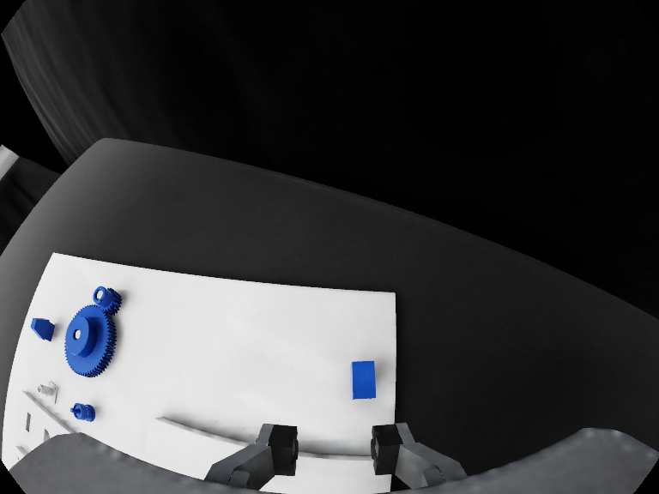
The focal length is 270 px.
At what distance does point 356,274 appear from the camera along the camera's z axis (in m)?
0.202

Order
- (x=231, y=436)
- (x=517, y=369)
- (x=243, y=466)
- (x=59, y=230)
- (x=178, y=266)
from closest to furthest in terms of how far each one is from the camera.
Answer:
(x=243, y=466) → (x=231, y=436) → (x=517, y=369) → (x=178, y=266) → (x=59, y=230)

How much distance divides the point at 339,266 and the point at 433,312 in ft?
0.261

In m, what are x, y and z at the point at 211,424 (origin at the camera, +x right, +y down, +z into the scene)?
(-0.074, 0.112, 0.134)

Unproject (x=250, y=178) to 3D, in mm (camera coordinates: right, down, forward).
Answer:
(-80, -70, 263)

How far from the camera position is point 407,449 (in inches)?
3.01

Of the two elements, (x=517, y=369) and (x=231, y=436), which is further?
(x=517, y=369)

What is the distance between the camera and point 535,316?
0.577 feet

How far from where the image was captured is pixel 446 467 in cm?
6.2

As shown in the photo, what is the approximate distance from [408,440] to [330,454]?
7.1 cm

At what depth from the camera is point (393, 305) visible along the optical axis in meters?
0.181

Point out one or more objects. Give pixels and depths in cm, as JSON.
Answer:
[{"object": "blue rectangular block", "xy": [366, 388], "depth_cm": 12.7}]

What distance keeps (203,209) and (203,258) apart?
5.8cm

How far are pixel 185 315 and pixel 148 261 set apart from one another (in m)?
0.077

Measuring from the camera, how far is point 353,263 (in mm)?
207

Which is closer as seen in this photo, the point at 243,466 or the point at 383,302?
the point at 243,466

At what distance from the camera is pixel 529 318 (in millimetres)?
176

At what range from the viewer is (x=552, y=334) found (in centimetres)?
16.6
